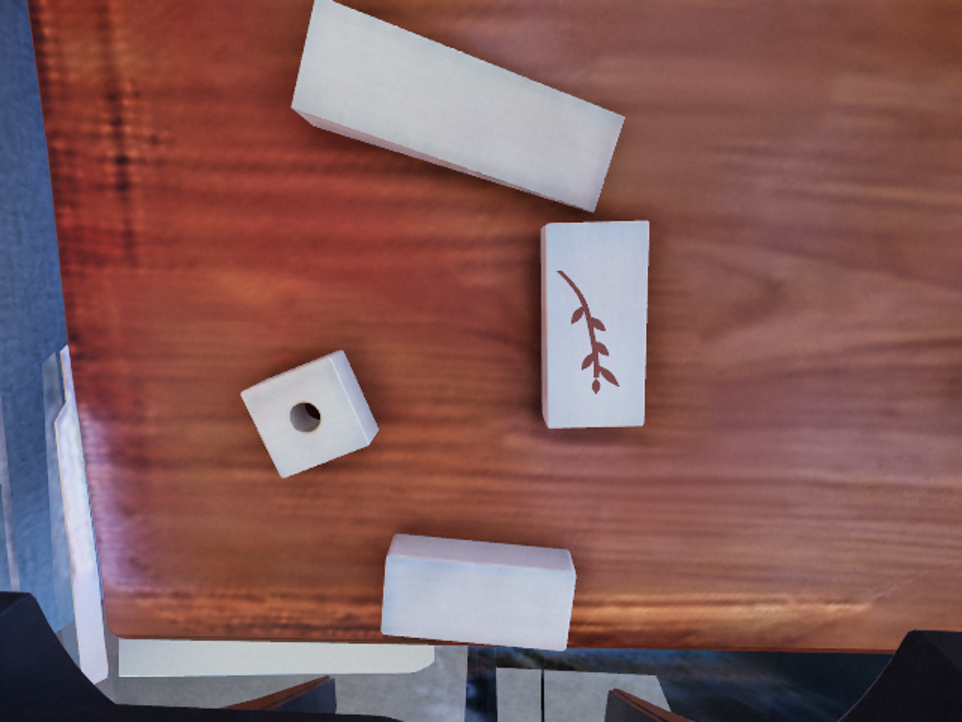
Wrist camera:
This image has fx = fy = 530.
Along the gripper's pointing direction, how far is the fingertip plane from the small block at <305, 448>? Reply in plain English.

The approach-axis offset between the TCP and the small block at <305, 448> is 3.8 cm.

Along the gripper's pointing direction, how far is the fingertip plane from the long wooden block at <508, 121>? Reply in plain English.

The approach-axis offset between the TCP and the long wooden block at <508, 121> is 5.9 cm.

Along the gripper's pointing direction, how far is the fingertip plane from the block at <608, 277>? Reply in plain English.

The approach-axis offset between the TCP and the block at <608, 277> is 4.6 cm.

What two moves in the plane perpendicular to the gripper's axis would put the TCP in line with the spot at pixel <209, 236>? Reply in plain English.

Aligning the claw with the spot at pixel <209, 236> in gripper coordinates takes 8.4 cm to the left and 11.6 cm up.

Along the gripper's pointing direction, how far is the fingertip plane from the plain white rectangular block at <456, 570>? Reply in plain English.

The approach-axis offset between the TCP and the plain white rectangular block at <456, 570> is 3.2 cm.

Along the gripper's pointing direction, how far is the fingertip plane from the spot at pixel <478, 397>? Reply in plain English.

The approach-axis offset between the TCP and the spot at pixel <478, 397> is 5.5 cm.

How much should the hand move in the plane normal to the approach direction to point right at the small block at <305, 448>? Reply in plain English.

In gripper coordinates, pointing the fingers straight at the small block at <305, 448> calls for a shift of 5.2 cm to the left and 5.5 cm up.

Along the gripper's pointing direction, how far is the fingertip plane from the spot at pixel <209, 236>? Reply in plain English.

The approach-axis offset between the TCP and the spot at pixel <209, 236> is 6.1 cm.

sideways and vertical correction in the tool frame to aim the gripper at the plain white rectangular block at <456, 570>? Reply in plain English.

The in-plane displacement from the gripper axis to the plain white rectangular block at <456, 570> amounts to 0.6 cm to the left and 1.4 cm up.

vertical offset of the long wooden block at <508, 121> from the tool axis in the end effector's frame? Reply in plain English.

The gripper's vertical error to the long wooden block at <508, 121>, expressed in its own frame, is 14.9 cm up.

